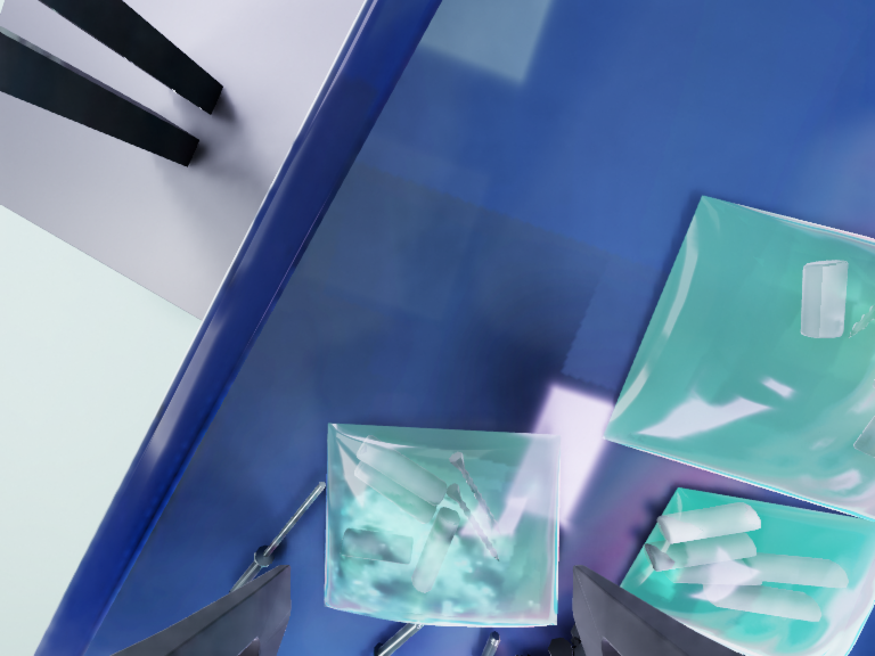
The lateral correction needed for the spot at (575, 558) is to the right.
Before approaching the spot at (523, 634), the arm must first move 0.028 m to the right and 0.025 m down.
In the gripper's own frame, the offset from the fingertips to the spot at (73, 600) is 0.109 m to the left, 0.012 m down and 0.010 m forward.
